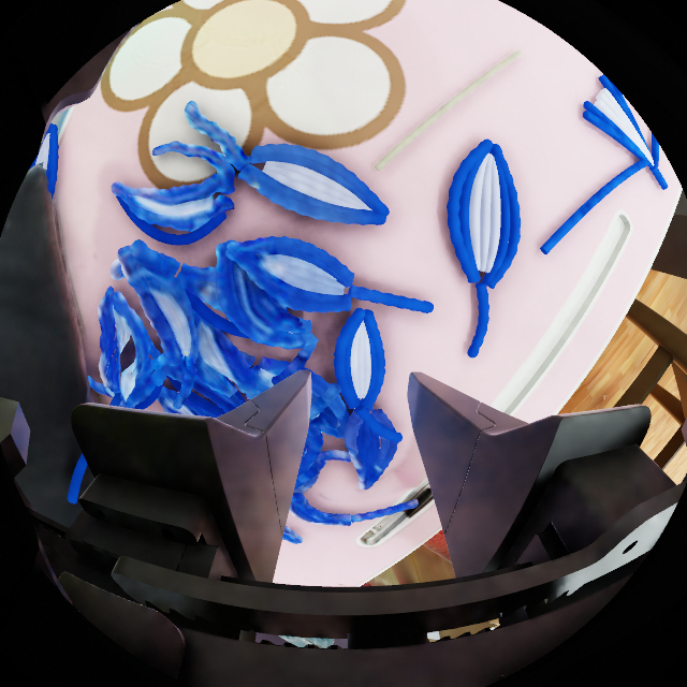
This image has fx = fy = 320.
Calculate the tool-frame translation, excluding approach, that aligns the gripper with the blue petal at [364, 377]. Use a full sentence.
It's 4 mm to the right and 14 mm down in the gripper's frame.
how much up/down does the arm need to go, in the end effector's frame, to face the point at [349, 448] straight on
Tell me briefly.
Estimate: 56 mm down.
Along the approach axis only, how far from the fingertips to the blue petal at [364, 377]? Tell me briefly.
34 mm forward.
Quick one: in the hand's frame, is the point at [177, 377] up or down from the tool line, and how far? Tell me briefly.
It's 19 mm down in the gripper's frame.
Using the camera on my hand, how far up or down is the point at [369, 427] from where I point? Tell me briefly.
Go 44 mm down.
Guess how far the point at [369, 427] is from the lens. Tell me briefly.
The depth is 162 mm.
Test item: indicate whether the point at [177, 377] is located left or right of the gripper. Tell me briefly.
Left for the point at [177, 377].
